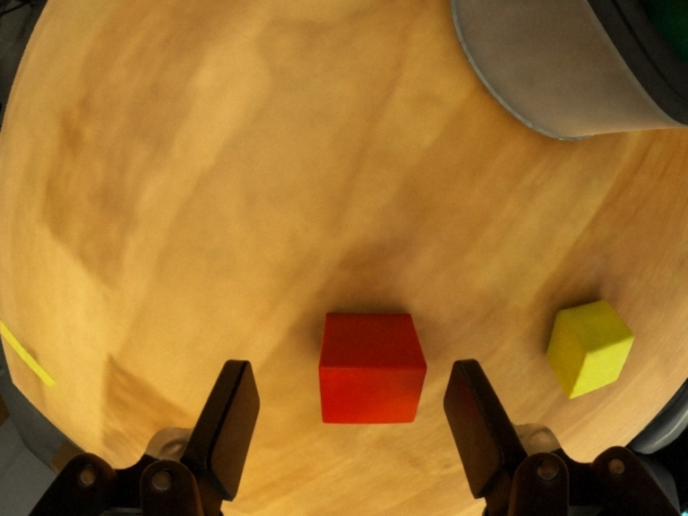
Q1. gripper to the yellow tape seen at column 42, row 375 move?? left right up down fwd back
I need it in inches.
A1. 10.5in to the left, then 3.3in down, then 1.3in forward

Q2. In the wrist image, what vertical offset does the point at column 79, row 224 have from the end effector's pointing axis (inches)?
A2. 1.7in up

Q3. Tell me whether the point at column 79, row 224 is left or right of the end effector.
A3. Left

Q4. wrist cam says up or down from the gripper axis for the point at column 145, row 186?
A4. Up

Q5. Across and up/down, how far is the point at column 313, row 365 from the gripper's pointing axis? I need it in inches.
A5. 0.6in to the left, then 0.9in down

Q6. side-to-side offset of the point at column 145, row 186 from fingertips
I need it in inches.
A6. 3.2in to the left

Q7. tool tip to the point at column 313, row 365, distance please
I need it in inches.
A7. Approximately 1.5in

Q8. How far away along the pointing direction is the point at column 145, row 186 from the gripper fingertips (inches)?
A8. Approximately 1.3in

